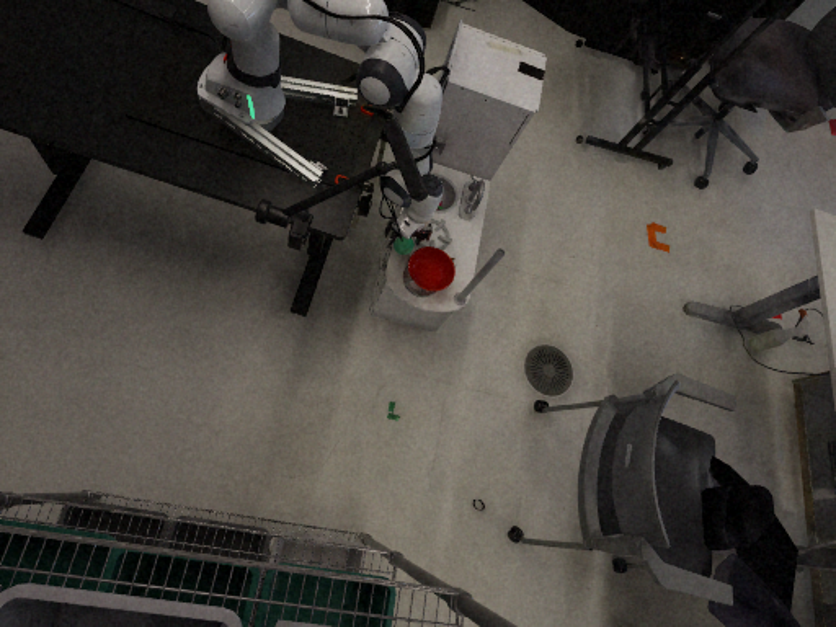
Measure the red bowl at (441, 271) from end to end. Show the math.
Physical size ≈ 15.7 cm
Opposite edges: (408, 268), (455, 268)
Size in the image = 455 - 408 = 47 px
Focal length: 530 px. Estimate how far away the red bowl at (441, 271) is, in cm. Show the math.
Distance from the camera = focal length × physical size / size in the image = 530 × 15.7 / 47 = 177.0 cm
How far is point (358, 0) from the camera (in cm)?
104.4
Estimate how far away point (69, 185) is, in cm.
197.9
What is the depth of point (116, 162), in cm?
132.7
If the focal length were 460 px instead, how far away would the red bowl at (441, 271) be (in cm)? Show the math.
Distance from the camera = focal length × physical size / size in the image = 460 × 15.7 / 47 = 153.7 cm
